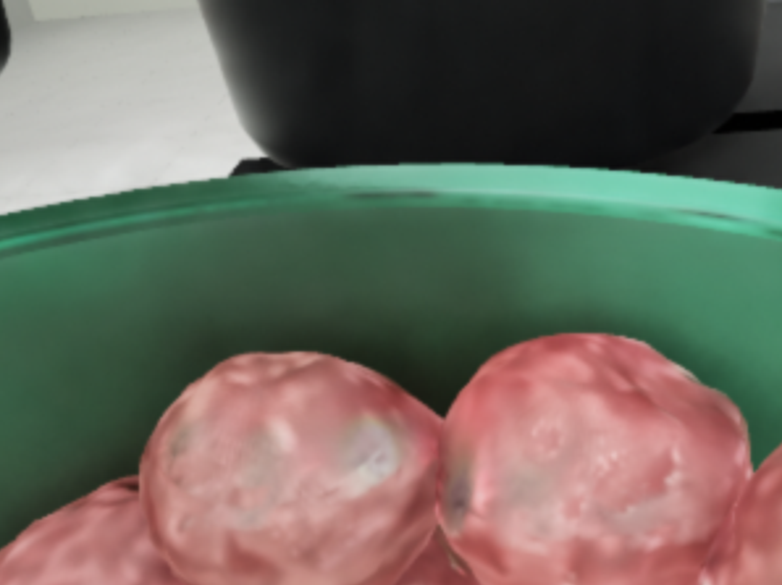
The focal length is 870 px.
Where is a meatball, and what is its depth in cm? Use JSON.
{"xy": [334, 507], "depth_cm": 16.8}
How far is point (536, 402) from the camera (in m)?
0.168
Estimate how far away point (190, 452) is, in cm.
17.2
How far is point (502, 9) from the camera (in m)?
0.520
